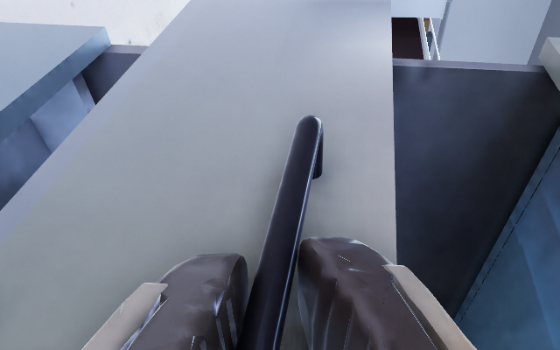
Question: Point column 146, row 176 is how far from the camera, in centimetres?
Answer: 14.3 cm

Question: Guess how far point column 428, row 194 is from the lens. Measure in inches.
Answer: 17.9 in

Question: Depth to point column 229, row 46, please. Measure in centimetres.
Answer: 21.6 cm

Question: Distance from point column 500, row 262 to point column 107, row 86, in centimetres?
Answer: 49.0 cm

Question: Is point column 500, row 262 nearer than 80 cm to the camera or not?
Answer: yes

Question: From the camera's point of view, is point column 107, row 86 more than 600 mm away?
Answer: no

